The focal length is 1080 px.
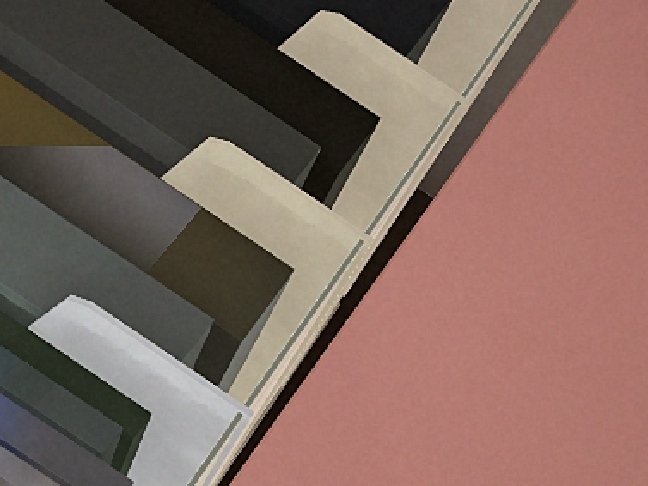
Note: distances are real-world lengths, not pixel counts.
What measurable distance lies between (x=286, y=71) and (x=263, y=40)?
1.7 cm

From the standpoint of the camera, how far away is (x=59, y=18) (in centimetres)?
40.7

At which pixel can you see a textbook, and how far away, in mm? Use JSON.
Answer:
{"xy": [19, 431], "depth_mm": 335}

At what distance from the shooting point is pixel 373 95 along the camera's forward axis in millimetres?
438

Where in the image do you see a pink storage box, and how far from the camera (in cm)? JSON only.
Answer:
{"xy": [629, 330], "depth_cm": 36.4}

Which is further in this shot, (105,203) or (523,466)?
(105,203)

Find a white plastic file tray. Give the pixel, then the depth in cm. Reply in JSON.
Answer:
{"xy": [401, 145], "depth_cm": 44.9}

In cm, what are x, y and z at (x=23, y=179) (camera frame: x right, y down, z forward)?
(-10.6, -2.2, 38.5)

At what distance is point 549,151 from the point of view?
15.55 inches

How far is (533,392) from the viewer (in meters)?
0.340

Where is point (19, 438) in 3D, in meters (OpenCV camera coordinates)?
(-0.095, 0.061, 0.334)

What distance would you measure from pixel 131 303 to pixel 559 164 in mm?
160

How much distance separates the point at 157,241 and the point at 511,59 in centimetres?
43.6

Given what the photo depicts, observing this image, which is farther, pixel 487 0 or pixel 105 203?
pixel 487 0

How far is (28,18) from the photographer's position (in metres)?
0.403

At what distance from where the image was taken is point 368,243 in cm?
37.0

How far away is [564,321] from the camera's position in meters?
0.358

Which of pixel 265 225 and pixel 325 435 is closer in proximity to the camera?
pixel 325 435

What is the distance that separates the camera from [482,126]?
2.673ft

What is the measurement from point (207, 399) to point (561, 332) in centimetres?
11.8
